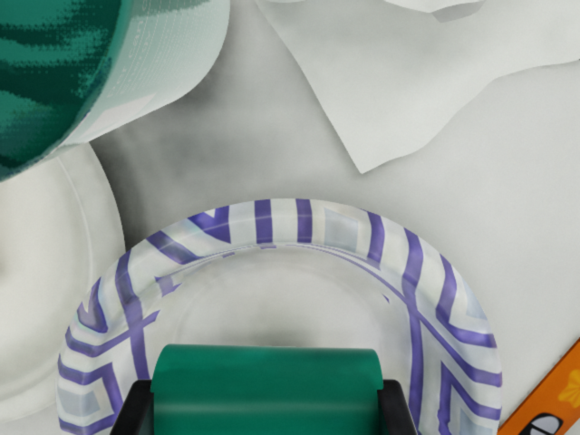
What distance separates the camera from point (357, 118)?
154 mm

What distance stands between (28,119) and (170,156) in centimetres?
11.4

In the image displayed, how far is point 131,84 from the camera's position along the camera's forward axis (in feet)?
0.22

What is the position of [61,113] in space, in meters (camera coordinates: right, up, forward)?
(-0.025, 0.012, 0.052)

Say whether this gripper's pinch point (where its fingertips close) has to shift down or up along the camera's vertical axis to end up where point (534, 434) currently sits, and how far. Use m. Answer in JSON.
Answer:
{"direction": "down", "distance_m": 0.043}

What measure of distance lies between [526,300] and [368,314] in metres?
0.06

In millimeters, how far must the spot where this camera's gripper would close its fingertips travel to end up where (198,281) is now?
55

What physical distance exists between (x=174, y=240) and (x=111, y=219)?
3.2cm

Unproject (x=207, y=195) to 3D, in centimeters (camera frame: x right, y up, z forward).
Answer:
(-2.9, 0.8, 16.7)

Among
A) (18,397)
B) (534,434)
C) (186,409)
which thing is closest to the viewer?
(186,409)

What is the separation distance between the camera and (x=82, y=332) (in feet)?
0.46

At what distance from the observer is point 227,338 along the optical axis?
18.2 cm

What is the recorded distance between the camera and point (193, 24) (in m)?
0.09

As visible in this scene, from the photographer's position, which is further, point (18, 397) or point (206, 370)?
point (18, 397)

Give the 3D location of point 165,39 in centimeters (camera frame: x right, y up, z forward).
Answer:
(-1.9, 2.7, 7.1)

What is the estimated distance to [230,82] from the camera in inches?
6.05

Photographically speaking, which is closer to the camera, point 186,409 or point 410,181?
point 186,409

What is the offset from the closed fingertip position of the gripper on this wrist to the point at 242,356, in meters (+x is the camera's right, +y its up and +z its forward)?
(-0.007, 0.012, -0.007)

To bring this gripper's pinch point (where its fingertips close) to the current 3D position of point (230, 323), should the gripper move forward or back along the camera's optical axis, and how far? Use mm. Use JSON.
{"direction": "forward", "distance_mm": 47}

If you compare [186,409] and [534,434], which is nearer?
[186,409]

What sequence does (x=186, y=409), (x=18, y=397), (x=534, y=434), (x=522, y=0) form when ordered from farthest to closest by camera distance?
(x=534, y=434), (x=18, y=397), (x=522, y=0), (x=186, y=409)

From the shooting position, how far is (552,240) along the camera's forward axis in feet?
0.57

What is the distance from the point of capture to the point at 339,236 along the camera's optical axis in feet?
0.43

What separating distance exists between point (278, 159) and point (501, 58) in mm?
79

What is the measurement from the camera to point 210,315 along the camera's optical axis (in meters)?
0.18

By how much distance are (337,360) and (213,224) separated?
0.165 ft

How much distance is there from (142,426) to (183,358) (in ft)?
0.07
